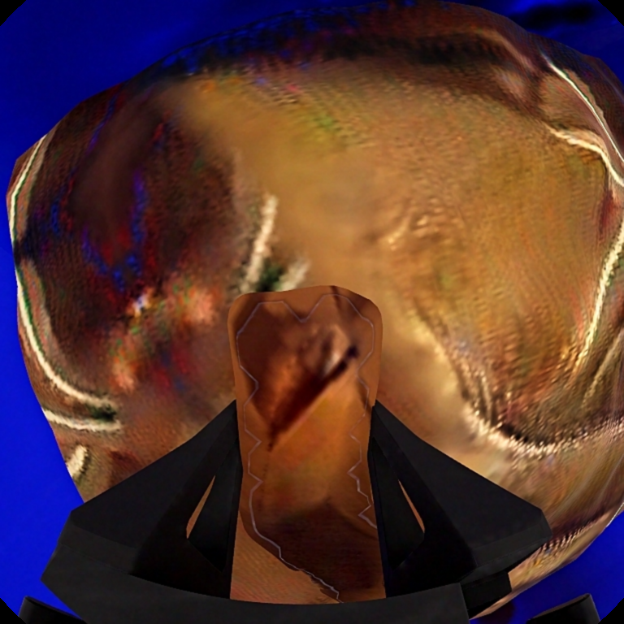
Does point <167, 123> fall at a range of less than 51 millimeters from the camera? No
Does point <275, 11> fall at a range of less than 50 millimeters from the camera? No
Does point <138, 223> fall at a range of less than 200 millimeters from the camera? Yes
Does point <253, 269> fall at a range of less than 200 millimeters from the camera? Yes
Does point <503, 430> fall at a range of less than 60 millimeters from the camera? No
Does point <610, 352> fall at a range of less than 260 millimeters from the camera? Yes
